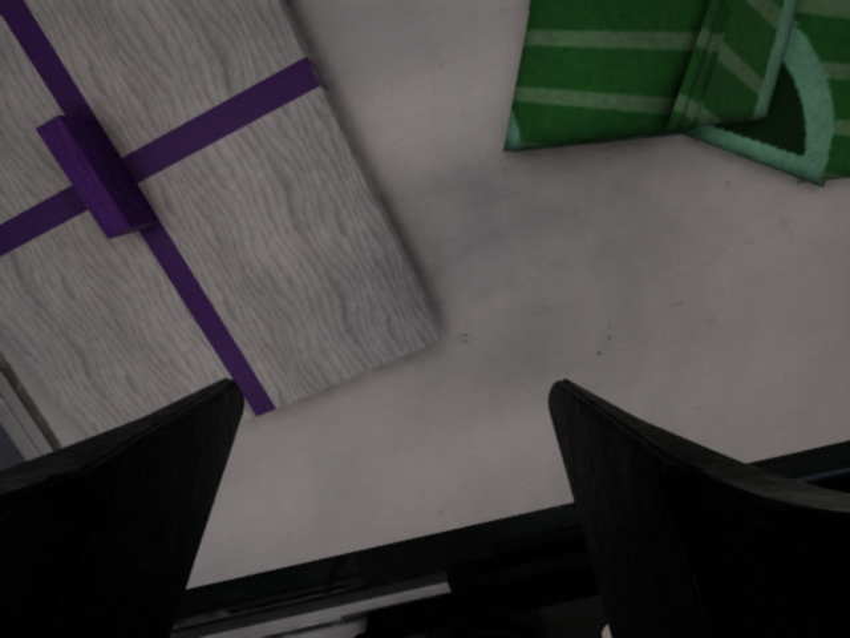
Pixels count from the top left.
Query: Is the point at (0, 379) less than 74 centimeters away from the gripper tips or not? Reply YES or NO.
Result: YES
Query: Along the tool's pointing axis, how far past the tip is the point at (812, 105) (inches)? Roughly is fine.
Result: About 6 inches.
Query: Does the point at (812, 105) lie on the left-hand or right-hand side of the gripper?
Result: Right!
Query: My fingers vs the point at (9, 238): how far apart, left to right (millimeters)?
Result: It's 218 millimeters left.
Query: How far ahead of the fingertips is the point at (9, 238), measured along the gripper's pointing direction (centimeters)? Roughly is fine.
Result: About 13 centimeters.
